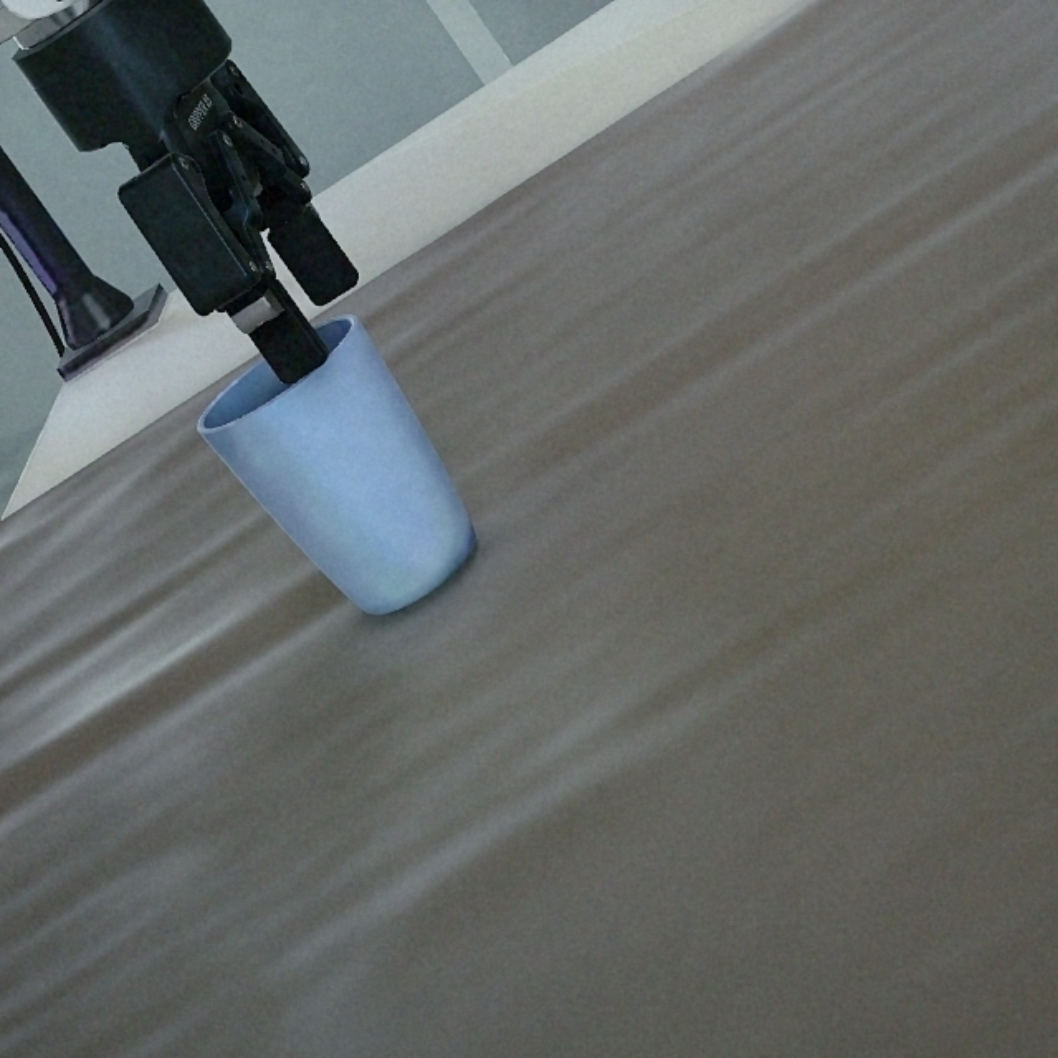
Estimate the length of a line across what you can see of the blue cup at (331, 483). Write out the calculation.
Physical size ≈ 7.0 cm
Edge pixels: (274, 519), (423, 428)
Size in pixels = √((423 - 274)² + (519 - 428)²) = 175 px
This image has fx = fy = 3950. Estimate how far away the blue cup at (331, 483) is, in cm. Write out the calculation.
Distance = focal length · physical size / size in pixels = 3950 · 7.0 / 175 = 158.0 cm
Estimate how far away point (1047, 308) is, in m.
1.436
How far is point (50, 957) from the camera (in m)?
1.496
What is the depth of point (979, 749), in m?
1.143
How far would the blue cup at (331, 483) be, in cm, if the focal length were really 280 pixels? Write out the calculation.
Distance = focal length · physical size / size in pixels = 280 · 7.0 / 175 = 11.2 cm
